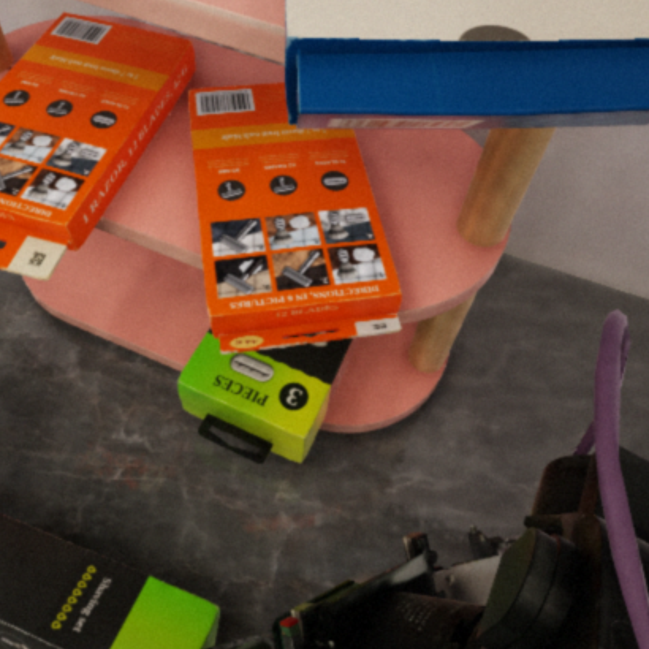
The camera sees the surface at x=342, y=279 at a depth of 33.2 centimeters.
The distance from the surface at x=290, y=580 to the black shaving razor box at x=35, y=600 is 17.6 centimeters.
The picture puts the surface at x=290, y=580 at a depth of 46.6 centimeters.
Judging by eye, the black shaving razor box at x=35, y=600 is 35.2 centimeters from the camera.
The picture puts the orange shaving razor pack at x=320, y=246 at a depth of 34.2 centimeters.
Measured from the camera, the surface at x=273, y=29 is 21.7 centimeters away.
Along the camera's viewing axis, the surface at x=124, y=599 is 36.1 centimeters out.
